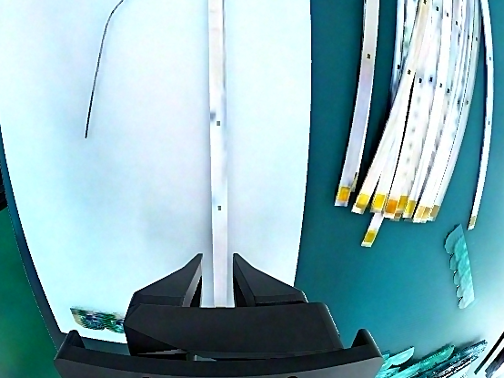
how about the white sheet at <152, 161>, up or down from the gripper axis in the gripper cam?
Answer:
Up
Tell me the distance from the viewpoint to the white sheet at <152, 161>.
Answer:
165 millimeters
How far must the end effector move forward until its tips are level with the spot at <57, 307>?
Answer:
15 millimeters
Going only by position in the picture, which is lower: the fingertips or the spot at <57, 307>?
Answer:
The spot at <57, 307>
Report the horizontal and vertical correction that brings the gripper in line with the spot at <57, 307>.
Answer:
Left by 139 millimeters, down by 71 millimeters
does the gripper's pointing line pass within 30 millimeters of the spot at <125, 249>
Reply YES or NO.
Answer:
NO
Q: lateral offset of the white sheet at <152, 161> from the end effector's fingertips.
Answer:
Left by 38 millimeters
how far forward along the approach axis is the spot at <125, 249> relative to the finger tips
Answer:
14 millimeters
